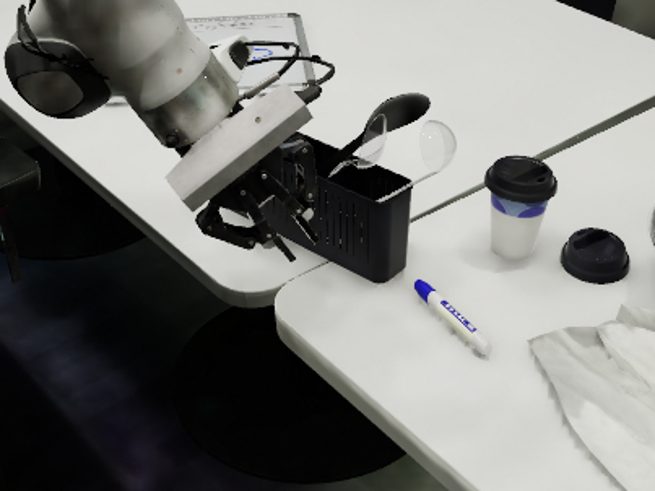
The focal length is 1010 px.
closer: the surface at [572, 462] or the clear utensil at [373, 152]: The surface at [572, 462]
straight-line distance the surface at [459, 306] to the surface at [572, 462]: 23.9 centimeters
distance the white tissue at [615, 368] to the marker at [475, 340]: 14.1 centimeters
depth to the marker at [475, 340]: 104.8 centimeters
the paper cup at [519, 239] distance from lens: 116.3 centimeters
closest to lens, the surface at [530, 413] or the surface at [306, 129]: The surface at [530, 413]
